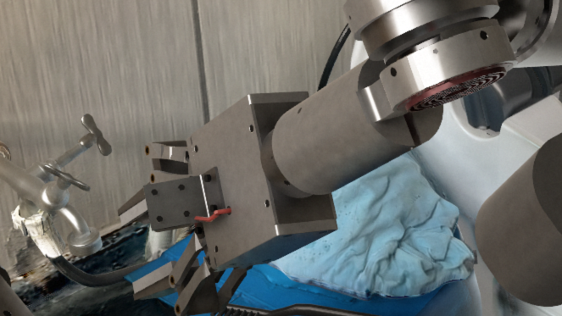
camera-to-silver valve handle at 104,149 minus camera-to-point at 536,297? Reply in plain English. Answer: by 0.693 metres
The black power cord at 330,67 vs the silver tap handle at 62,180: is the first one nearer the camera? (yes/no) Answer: no
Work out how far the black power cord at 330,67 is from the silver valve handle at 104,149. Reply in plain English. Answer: My estimate is 0.270 metres.
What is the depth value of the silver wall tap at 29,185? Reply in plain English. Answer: 1.124 metres.
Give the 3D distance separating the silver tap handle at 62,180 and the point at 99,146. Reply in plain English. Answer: Looks like 0.113 metres.
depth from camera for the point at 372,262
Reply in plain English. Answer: Its depth is about 1.158 metres.
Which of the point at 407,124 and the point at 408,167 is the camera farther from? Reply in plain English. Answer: The point at 408,167, by depth.
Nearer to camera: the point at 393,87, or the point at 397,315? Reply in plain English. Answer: It's the point at 393,87.
